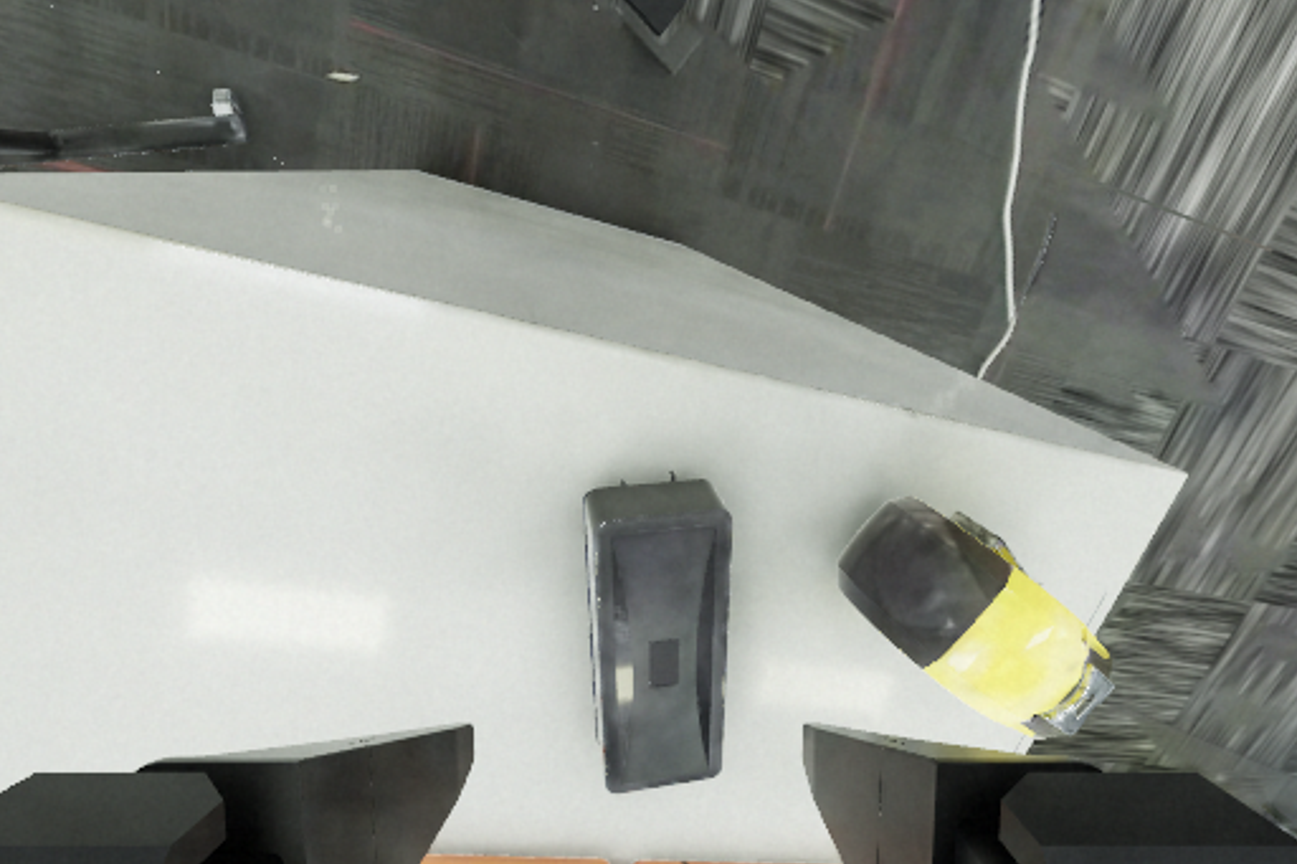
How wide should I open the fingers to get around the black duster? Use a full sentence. The real width of the black duster is roughly 5.0 cm.
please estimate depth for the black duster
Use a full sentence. From where the picture was taken, the black duster is about 26.6 cm away.
